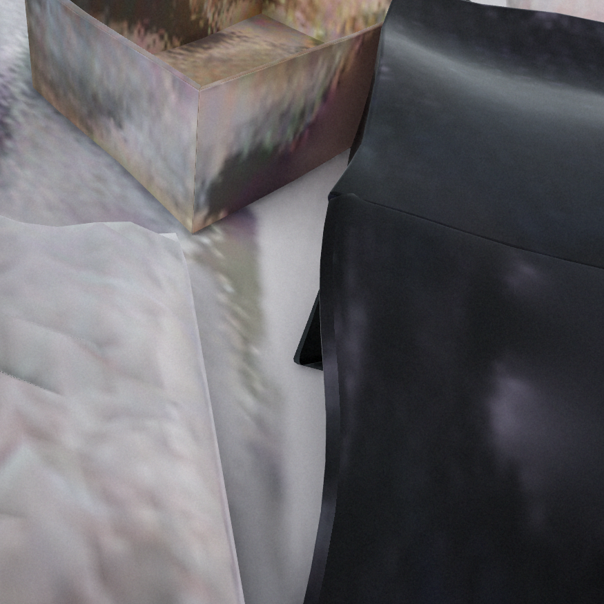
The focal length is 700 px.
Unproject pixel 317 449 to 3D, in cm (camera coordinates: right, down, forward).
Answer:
(0.3, 3.0, 14.2)

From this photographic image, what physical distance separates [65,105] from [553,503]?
0.749ft

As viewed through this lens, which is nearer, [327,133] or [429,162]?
[429,162]

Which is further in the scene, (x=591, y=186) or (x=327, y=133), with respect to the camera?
(x=327, y=133)

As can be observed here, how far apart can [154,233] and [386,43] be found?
10.5cm

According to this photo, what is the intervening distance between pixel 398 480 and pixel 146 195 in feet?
0.50

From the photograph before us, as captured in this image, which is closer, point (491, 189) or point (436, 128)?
point (491, 189)

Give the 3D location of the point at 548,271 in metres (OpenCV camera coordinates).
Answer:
(0.045, -0.006, 0.125)

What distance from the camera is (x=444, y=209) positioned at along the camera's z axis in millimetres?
137

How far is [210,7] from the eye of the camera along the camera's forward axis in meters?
0.37

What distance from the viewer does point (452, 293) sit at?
118 mm

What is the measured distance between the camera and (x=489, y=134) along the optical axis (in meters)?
0.17

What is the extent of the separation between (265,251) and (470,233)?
3.29 inches

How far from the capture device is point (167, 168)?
0.21 meters

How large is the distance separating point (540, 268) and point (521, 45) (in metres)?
0.15

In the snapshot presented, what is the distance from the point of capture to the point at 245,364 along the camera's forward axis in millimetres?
161

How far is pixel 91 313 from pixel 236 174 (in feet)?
0.29

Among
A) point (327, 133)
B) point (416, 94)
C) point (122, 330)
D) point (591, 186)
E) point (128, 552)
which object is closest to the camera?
point (128, 552)

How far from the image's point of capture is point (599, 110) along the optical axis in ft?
0.66

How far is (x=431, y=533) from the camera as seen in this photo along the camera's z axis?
0.307 ft

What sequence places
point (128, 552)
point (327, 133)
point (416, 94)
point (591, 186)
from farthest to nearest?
point (327, 133)
point (416, 94)
point (591, 186)
point (128, 552)

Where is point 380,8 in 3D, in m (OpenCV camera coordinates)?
(0.040, -0.151, 0.354)

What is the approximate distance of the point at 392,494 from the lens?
0.10 metres
